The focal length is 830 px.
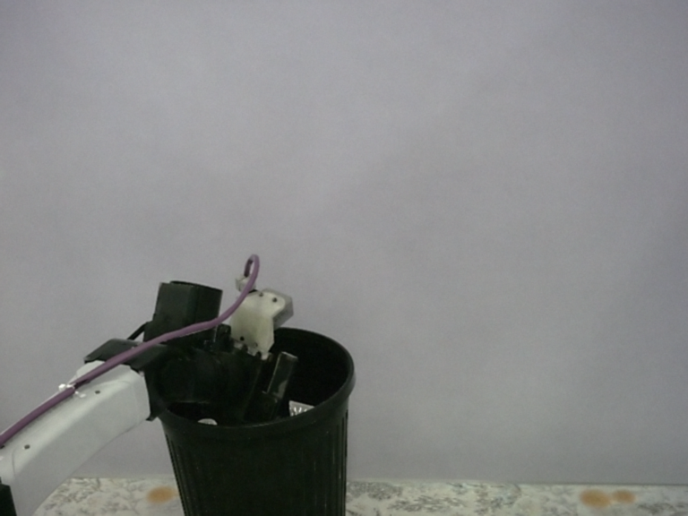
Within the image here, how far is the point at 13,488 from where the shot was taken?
603 millimetres

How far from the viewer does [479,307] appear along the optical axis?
44.98 inches

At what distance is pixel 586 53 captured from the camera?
1.01 meters

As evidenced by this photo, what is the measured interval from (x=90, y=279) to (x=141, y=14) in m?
0.38

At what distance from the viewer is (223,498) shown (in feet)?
2.97

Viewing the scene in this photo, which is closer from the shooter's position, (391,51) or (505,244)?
(391,51)

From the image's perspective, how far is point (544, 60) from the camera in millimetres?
1015

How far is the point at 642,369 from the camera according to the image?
45.48 inches

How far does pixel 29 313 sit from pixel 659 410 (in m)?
0.92

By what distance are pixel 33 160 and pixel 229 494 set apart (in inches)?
21.16

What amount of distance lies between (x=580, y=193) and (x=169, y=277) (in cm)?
57.2

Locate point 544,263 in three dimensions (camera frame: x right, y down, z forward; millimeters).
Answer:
(269, 8, 1111)

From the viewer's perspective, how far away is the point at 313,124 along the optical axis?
1.07 m

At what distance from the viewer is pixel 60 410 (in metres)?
0.68

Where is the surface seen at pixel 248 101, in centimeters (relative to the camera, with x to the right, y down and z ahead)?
(-12.3, -20.1, 106.6)

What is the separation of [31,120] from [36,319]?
296 mm

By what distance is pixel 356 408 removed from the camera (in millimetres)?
1219

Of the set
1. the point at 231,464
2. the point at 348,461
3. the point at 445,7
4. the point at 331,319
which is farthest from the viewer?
the point at 348,461

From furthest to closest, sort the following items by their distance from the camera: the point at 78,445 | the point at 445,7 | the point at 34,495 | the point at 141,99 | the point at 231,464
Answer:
the point at 141,99, the point at 445,7, the point at 231,464, the point at 78,445, the point at 34,495

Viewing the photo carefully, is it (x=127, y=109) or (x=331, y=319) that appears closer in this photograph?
(x=127, y=109)

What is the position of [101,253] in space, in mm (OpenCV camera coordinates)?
(-341, -6, 1163)

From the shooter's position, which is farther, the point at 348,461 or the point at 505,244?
the point at 348,461

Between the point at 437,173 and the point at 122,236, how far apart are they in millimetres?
443
